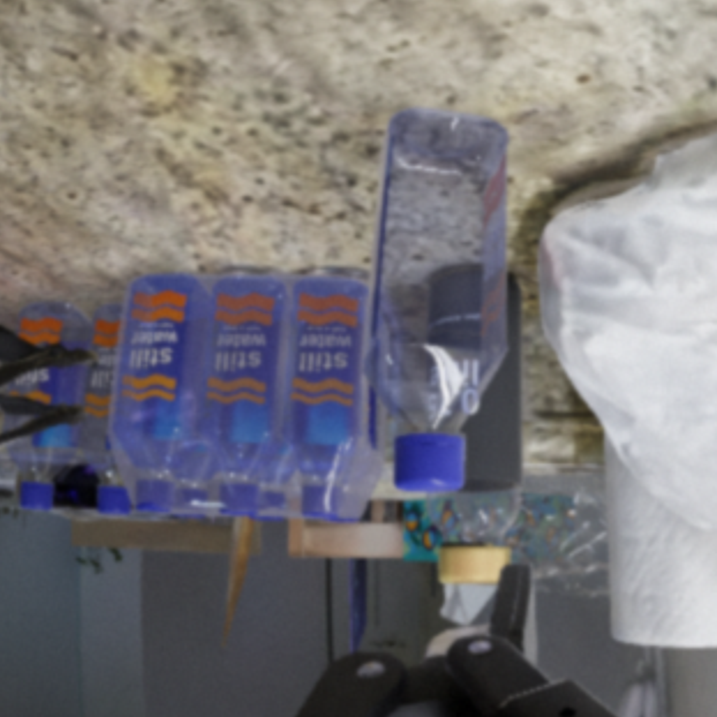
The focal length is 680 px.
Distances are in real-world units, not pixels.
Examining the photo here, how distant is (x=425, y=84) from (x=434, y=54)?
22 mm

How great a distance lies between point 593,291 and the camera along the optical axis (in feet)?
1.11

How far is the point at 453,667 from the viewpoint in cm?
10.3

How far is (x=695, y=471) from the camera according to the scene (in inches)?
13.57

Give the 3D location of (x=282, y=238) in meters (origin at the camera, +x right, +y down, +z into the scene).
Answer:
(-0.055, -0.083, 0.473)

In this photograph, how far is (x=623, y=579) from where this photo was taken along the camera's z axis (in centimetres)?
46.9

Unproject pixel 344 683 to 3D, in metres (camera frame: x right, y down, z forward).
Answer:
(-0.004, 0.052, 0.102)

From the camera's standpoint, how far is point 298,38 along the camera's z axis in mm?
279

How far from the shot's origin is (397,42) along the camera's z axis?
27.8cm

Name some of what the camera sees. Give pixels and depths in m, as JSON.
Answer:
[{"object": "water bottle", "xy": [443, 376], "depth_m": 0.283}]

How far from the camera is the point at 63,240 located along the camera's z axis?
477 millimetres

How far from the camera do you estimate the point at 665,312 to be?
308mm

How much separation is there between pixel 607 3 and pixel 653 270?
13.5 cm
